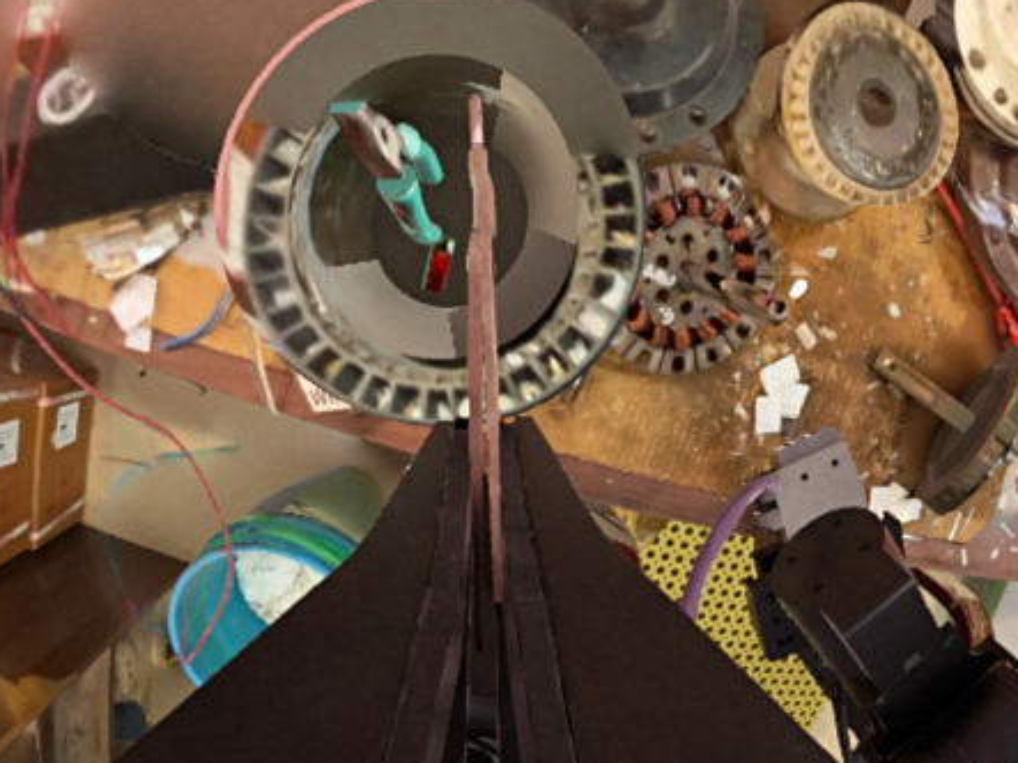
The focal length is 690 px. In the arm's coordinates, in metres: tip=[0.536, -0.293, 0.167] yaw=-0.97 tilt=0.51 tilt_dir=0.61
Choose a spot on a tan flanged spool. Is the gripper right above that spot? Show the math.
Tan flanged spool: pixel (895, 118)
Going straight down, the gripper lands at: (488, 308)
Error right in the picture ≈ 0.233 m
Error up in the picture ≈ 0.110 m
Picture right, in the arm's axes = (cos(yaw), sin(yaw)) = (cos(-0.97), sin(-0.97)) = (0.565, -0.825)
Picture up, in the arm's axes = (-sin(yaw), cos(yaw)) = (0.825, 0.565)
Move = error right × picture right + error up × picture up = 0.233 × (0.565, -0.825) + 0.110 × (0.825, 0.565) = (0.222, -0.130) m
New position = tip + move = (0.536, -0.293) + (0.222, -0.130) = (0.758, -0.423) m
Distance to move = √(0.222² + (-0.130)²) = 0.257 m
Lined up (within 0.02 m)? 0.257 ≥ 0.02, so no
